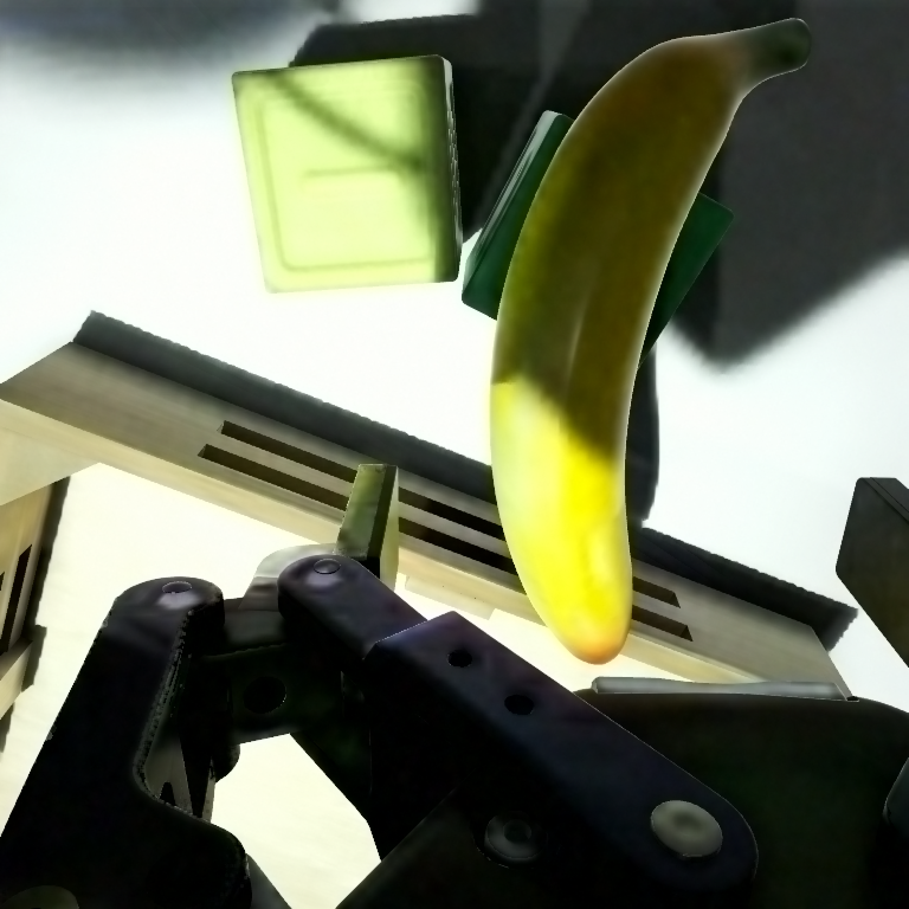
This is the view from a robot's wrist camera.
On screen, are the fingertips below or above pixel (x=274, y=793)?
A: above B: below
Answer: A: above
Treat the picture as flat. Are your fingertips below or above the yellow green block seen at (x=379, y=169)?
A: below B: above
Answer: A: below
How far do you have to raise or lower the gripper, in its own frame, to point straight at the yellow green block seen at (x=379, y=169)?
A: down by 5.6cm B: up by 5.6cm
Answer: B: up by 5.6cm
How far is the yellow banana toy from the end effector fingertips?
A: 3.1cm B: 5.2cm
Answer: B: 5.2cm
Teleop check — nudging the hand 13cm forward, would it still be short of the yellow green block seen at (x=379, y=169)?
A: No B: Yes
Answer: A: No
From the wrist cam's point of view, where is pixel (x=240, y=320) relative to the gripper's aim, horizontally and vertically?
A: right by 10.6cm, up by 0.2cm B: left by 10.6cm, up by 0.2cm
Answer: B: left by 10.6cm, up by 0.2cm
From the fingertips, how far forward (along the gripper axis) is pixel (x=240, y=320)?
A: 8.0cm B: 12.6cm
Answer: B: 12.6cm
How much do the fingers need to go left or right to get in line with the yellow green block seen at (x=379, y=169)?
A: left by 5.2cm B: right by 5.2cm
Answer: A: left by 5.2cm
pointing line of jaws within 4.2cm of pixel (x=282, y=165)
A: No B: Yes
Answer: A: No
